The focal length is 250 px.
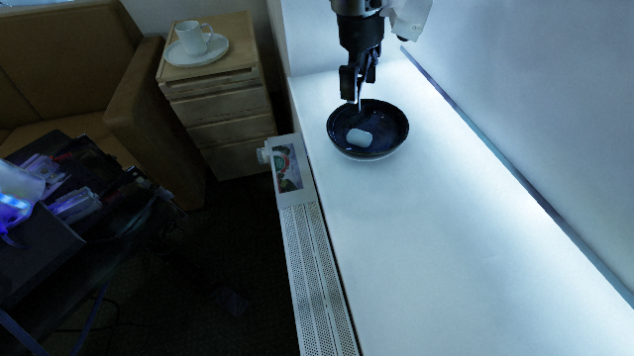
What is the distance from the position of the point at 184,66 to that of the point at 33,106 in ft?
3.146

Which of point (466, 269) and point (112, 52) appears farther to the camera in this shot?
point (112, 52)

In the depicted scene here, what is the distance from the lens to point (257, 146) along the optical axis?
1.308m

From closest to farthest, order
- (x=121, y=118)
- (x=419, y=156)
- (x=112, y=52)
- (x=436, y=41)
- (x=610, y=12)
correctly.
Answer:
(x=610, y=12) < (x=419, y=156) < (x=436, y=41) < (x=121, y=118) < (x=112, y=52)

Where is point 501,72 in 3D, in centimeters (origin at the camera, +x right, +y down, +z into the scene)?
(35.5, -20.3, 48.1)

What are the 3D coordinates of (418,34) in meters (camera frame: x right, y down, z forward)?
(0.131, -0.186, 0.323)

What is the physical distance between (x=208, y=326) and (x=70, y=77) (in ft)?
4.413

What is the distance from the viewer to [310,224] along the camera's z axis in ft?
2.243

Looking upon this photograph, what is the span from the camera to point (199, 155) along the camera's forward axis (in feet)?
4.813

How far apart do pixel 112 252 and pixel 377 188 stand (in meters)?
0.576

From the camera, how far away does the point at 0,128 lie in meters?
1.279

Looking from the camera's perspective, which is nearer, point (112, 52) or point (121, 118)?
point (121, 118)

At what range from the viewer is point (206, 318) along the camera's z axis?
3.588 feet

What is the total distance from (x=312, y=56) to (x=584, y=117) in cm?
65.7

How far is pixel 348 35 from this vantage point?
384mm

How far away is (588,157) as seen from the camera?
1.215 ft

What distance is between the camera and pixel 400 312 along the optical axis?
0.398m

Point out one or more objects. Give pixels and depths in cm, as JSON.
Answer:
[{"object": "white mug", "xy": [187, 38], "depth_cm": 94.9}, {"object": "dark blue bowl", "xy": [391, 129], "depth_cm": 61.3}]
